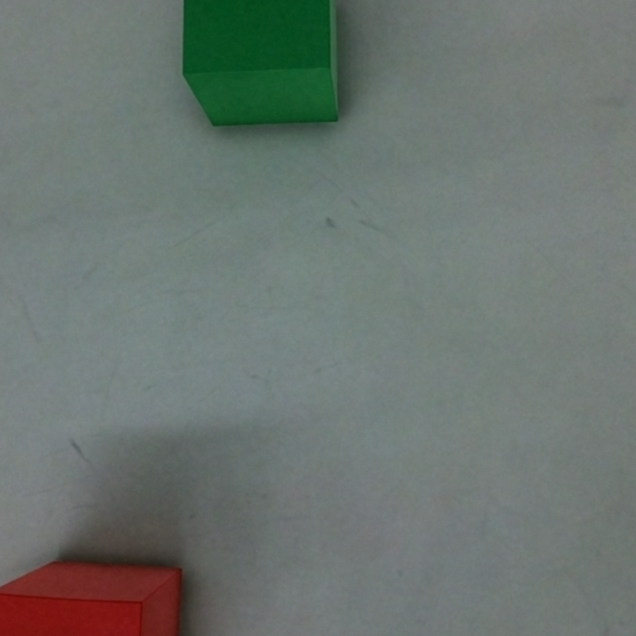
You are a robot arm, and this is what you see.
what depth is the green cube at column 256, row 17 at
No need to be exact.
26cm
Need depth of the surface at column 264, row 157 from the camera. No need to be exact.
30cm
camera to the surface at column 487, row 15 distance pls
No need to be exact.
30cm
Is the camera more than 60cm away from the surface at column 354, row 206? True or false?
false
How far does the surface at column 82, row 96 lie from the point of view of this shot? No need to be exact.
31cm
